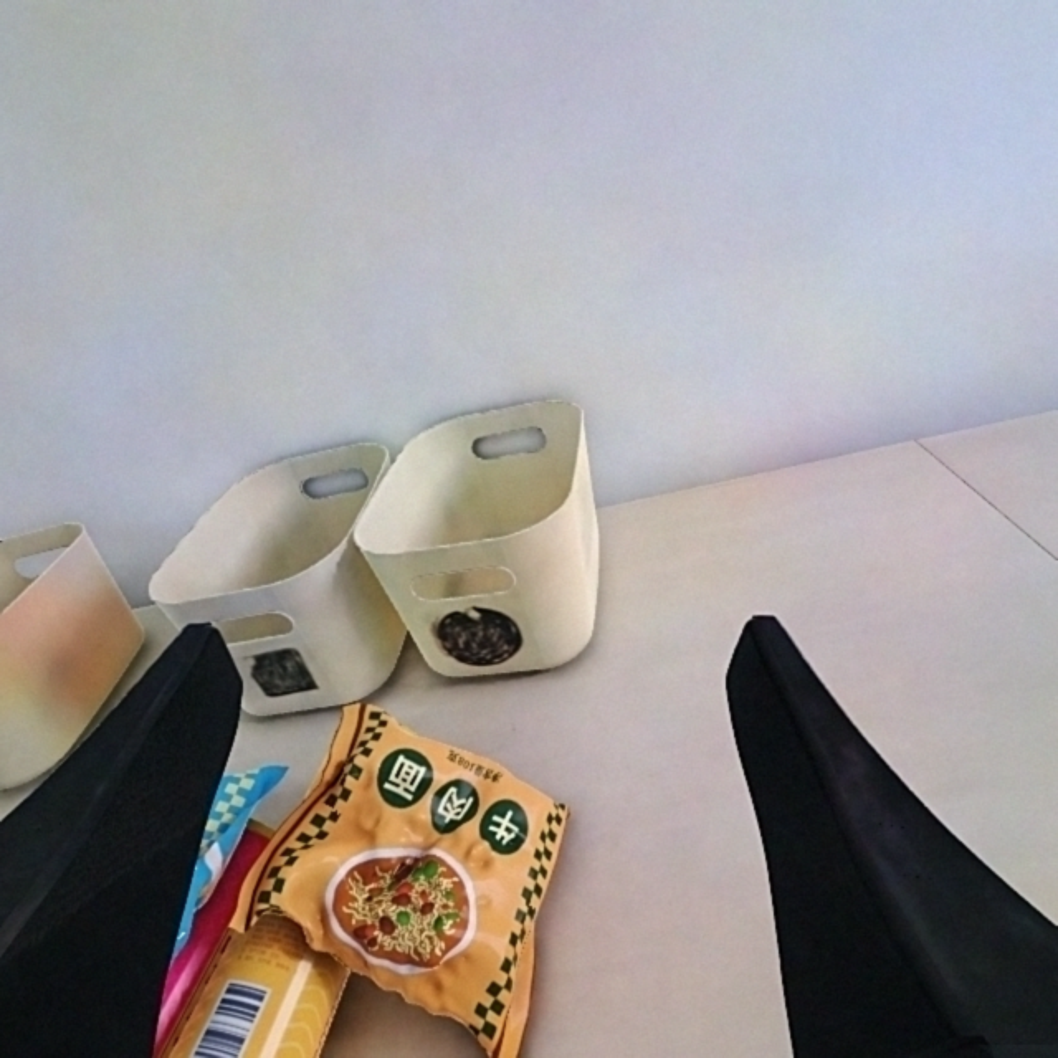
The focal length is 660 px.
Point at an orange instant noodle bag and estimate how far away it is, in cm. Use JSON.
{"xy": [427, 830], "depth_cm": 36.8}
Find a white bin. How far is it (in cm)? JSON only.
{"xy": [478, 609], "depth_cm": 50.4}
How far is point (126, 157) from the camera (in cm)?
56.2
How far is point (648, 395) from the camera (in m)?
0.673
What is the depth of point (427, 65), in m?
0.528
